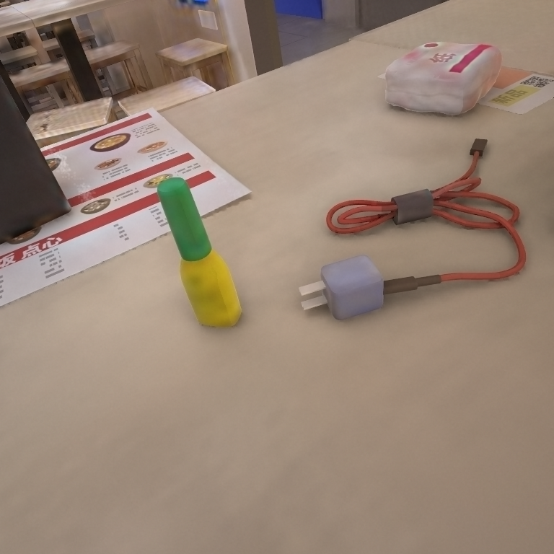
Q: The grey charger at (343, 295) or the stool at (195, 55), farther from camera?
A: The more distant is the stool.
Q: the spot at pixel (484, 22) vs the spot at pixel (282, 112), which is further away
A: Farther: the spot at pixel (484, 22)
Q: What's the camera depth reading for the spot at pixel (104, 387)?
A: Its depth is about 0.257m.
Q: How far is the stool at (195, 55) from the grey charger at (343, 295)?
A: The distance is about 2.038m.
Q: Next: depth of the spot at pixel (71, 323) minus depth of the spot at pixel (414, 288).
A: The spot at pixel (71, 323) sits 0.040m further back.
Q: Is it the spot at pixel (122, 445) or the spot at pixel (24, 255) that's farther from the camera?
A: The spot at pixel (24, 255), by depth.
Q: What distance is there between the spot at pixel (484, 22) and the spot at pixel (122, 445)?
A: ~0.755m
